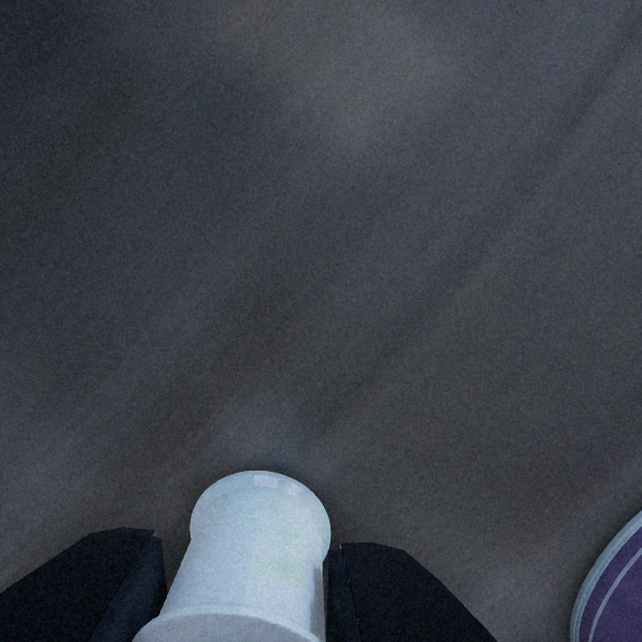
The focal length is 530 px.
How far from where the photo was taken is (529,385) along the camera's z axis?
4.21 inches

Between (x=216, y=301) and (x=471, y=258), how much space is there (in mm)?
52

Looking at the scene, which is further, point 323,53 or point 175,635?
point 323,53

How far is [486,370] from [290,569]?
0.186 ft

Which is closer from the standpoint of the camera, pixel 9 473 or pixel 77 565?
pixel 77 565

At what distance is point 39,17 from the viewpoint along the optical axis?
0.094m

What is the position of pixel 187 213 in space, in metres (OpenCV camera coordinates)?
(-0.026, -0.021, 0.100)

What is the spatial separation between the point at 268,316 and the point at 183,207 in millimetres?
27

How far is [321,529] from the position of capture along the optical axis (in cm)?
10.3

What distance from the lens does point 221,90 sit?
9.8cm

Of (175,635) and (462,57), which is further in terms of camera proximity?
(462,57)

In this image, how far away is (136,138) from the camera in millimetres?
98

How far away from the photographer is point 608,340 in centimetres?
10.7

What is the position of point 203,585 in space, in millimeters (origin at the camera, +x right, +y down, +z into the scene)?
(-16, 38, 67)

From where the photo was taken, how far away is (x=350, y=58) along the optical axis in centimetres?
9.8

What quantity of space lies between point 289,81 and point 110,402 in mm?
76

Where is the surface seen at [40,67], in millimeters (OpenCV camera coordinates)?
(-62, -55, 95)

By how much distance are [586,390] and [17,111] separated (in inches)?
5.56

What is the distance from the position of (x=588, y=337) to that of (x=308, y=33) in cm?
8.9

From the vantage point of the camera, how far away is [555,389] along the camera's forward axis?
0.352ft

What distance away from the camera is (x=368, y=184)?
0.101 metres
